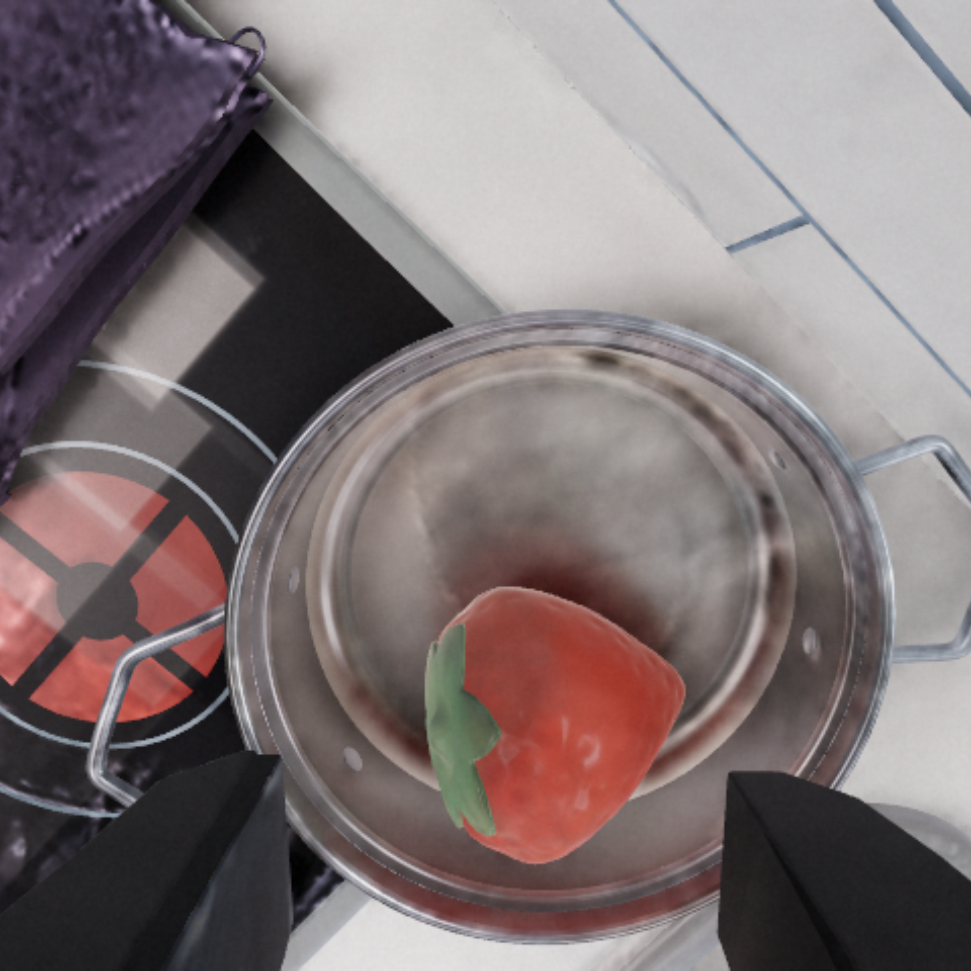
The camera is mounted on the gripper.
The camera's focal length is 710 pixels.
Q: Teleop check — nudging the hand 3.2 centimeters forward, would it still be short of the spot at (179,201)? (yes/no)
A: yes
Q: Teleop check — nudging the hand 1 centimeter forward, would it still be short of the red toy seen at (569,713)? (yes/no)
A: yes
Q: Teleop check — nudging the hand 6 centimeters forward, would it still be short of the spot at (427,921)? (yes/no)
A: no
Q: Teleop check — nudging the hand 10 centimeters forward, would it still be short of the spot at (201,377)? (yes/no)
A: no
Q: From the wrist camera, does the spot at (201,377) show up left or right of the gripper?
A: left
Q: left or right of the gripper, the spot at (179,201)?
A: left
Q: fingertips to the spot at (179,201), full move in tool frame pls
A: left 5.6 centimeters / up 7.9 centimeters / forward 5.5 centimeters
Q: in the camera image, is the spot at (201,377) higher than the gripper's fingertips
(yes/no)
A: yes
